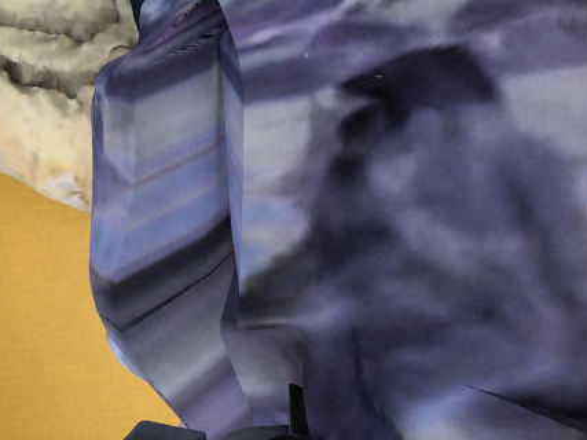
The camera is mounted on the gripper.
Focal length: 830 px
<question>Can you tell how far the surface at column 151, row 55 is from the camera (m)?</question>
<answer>0.129 metres.</answer>
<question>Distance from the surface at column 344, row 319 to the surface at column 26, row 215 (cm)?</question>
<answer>28.3 centimetres.</answer>
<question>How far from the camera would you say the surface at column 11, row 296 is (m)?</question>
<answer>0.402 metres.</answer>
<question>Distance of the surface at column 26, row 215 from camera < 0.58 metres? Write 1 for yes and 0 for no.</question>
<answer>1</answer>
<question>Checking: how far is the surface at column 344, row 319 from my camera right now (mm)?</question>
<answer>132 millimetres.</answer>
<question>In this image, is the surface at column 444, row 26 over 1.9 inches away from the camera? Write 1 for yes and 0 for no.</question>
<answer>1</answer>
